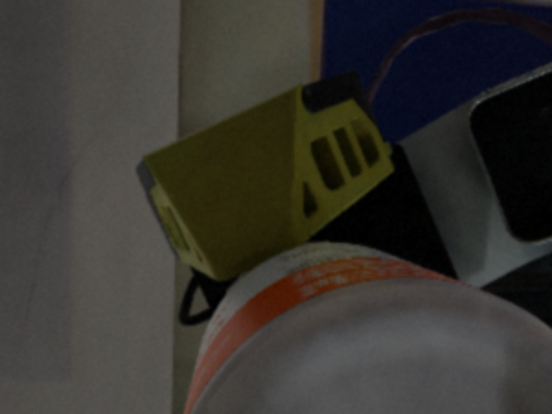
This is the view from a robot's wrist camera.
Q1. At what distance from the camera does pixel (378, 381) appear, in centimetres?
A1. 5.9 cm

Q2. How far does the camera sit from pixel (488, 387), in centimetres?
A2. 6.0 cm

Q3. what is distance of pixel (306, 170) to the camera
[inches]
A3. 5.2 in

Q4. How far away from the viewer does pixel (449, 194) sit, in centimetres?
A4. 21.1 cm

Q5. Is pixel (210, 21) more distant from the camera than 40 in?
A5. no

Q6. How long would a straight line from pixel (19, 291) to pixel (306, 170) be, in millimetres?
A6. 262 mm

